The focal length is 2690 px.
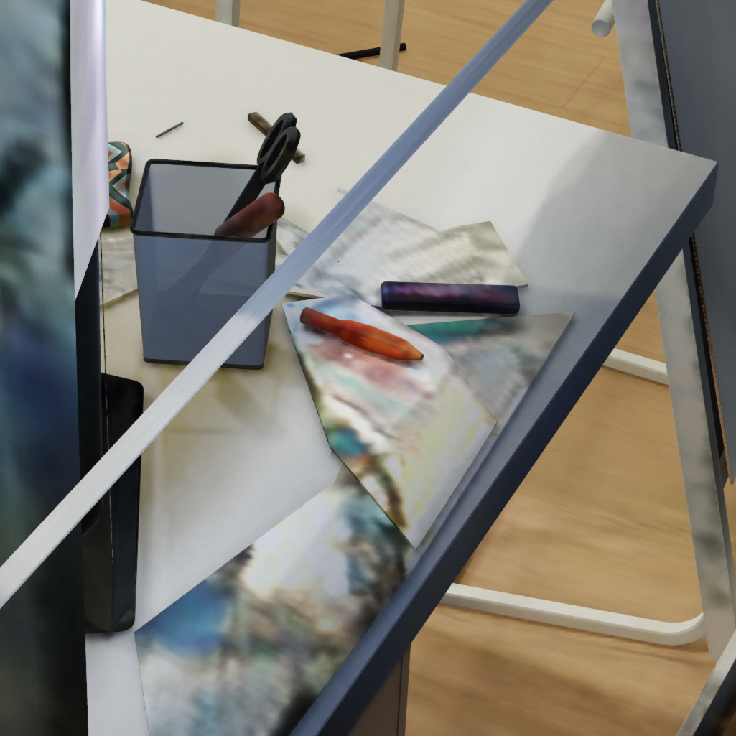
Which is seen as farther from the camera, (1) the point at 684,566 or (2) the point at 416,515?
(1) the point at 684,566

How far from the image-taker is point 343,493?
1.456 metres

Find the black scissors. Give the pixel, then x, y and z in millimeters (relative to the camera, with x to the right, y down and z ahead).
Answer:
(283,141), at (-48, -129, 1528)

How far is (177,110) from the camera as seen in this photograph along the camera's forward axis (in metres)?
1.772

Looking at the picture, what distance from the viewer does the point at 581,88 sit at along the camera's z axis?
10.704 ft

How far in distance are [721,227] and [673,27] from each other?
0.215 m

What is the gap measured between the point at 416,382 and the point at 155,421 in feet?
1.736

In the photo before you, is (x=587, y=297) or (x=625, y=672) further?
(x=625, y=672)

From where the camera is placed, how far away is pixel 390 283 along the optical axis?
1599 mm

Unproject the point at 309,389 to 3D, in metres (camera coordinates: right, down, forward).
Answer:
(-0.034, 0.012, 1.534)

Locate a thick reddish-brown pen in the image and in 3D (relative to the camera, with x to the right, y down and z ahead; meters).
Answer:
(258, 217), at (-0.061, -0.083, 1.487)

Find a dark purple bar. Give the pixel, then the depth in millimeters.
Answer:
(454,299), 1593 millimeters

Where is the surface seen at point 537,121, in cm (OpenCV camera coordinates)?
(11.2, -16.3, 178.0)

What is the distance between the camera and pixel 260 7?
3.391m

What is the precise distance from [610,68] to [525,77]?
0.361 feet

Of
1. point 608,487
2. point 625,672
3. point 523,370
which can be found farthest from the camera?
point 608,487

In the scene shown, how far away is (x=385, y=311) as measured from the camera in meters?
1.598

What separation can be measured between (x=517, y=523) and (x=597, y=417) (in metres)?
0.194

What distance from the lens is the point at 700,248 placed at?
7.310 feet

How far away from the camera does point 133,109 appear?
5.811 ft
